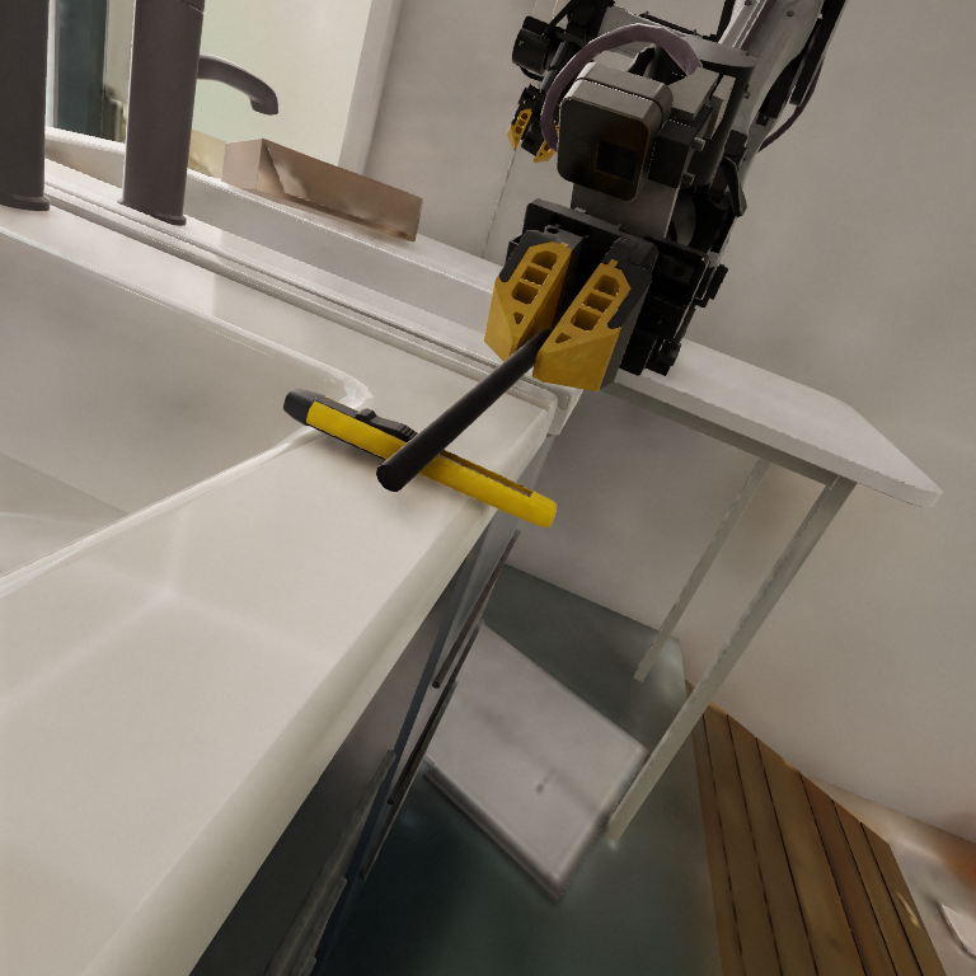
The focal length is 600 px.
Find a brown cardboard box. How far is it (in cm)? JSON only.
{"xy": [380, 207], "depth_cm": 101.9}
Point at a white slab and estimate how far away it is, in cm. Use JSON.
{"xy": [531, 774], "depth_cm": 109.8}
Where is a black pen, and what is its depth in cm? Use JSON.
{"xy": [526, 359], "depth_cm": 25.9}
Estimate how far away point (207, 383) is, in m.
0.29
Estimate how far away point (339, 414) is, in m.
0.21
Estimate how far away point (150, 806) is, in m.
0.09
